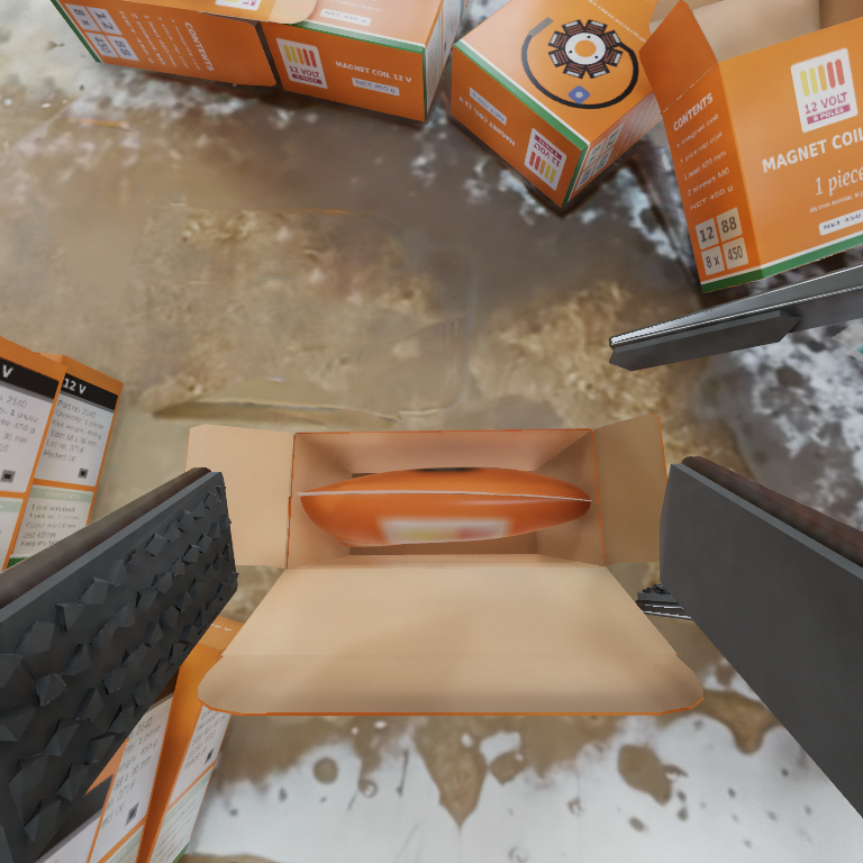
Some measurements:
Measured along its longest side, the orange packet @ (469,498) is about 4in.
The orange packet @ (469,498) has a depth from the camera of 6in.
